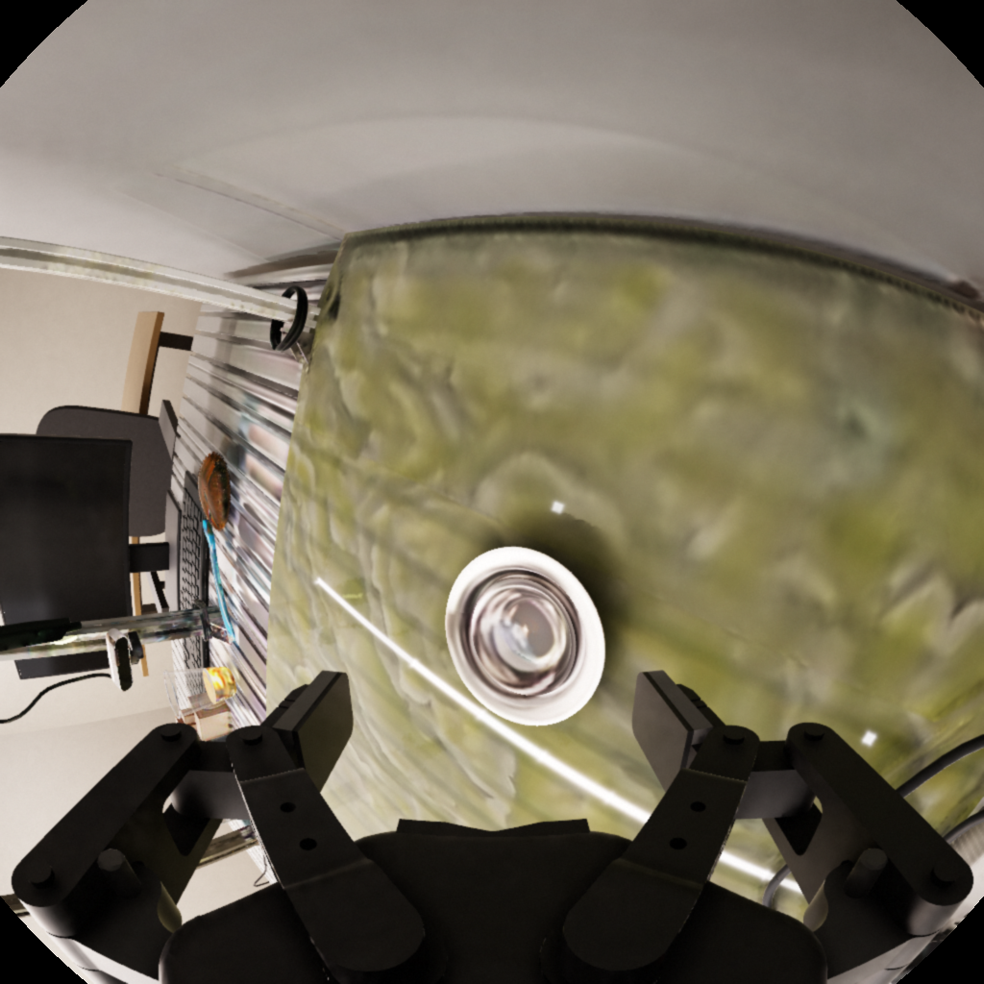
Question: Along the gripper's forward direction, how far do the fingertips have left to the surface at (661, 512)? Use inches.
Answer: Estimated 3.2in.

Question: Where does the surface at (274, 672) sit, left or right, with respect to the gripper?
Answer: Left, that's it.

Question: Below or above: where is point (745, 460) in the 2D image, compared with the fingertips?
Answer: Point (745, 460) appears above the fingertips in the 2D image.

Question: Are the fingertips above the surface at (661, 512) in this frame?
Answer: No.

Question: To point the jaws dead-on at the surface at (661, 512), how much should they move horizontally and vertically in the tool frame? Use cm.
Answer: To line the gripper up with the surface at (661, 512) in its own frame, it should move 8.2cm right and 5.0cm up.

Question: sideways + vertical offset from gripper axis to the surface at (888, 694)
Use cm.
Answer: It's 18.6cm right and 3.3cm down in the gripper's frame.

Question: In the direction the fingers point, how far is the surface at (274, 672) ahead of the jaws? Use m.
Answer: I'd say 0.318m.

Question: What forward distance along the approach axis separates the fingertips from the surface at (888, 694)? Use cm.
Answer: Looks like 0.6cm.

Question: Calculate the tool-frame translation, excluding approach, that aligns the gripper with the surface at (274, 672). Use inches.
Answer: In the gripper frame, pointing the fingers straight at the surface at (274, 672) calls for a shift of 10.1in left and 6.3in down.

